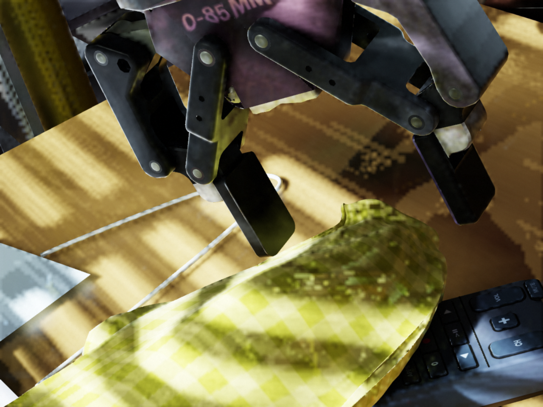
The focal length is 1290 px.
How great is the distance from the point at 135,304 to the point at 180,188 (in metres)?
0.09

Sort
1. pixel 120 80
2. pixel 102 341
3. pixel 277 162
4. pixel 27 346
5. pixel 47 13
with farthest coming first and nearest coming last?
pixel 47 13 > pixel 277 162 > pixel 27 346 > pixel 120 80 > pixel 102 341

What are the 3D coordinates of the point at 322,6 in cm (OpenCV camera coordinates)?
(1.6, -6.3, 41.0)

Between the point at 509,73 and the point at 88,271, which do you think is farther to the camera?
the point at 509,73

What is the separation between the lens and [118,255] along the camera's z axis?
1.900ft

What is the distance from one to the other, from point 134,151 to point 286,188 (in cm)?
11.6

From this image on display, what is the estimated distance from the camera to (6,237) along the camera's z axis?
0.62 meters

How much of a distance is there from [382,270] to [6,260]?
0.726 ft

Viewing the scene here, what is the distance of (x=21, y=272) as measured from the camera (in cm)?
57.9

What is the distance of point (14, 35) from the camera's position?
4.130 feet

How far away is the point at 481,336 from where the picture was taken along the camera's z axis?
0.43m

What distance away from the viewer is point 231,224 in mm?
576

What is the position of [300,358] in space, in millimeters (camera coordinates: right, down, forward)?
(9, 48, 402)

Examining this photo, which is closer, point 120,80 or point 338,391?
point 338,391

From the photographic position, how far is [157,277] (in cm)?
55.5

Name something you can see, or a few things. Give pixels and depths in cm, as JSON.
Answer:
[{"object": "bent wire", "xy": [46, 254], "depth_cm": 59.0}]

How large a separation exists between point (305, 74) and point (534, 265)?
0.432 ft

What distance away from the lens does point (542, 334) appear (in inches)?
16.80
